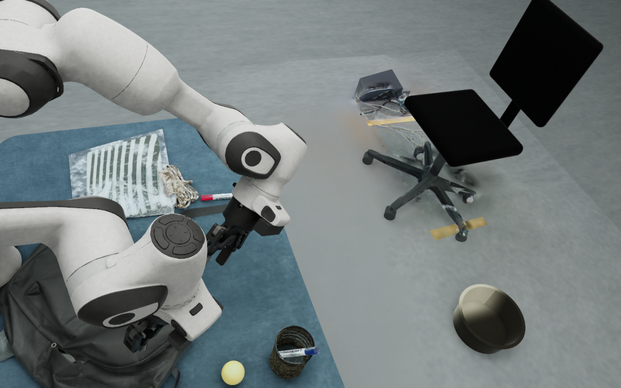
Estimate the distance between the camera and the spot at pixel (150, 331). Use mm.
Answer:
Estimated at 818 mm.
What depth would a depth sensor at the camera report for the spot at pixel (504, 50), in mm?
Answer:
Looks like 2272 mm.
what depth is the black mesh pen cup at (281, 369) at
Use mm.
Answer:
1075 mm.
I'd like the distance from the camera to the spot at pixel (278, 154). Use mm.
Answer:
943 mm from the camera.
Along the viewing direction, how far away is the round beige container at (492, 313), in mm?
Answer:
The camera is 2243 mm from the round beige container at (492, 313).
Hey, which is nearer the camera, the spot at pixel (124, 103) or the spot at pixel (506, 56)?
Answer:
The spot at pixel (124, 103), it seems.
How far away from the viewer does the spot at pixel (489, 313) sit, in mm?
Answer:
2240 mm, roughly.
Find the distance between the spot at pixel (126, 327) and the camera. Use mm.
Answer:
Somewhere near 1046 mm.
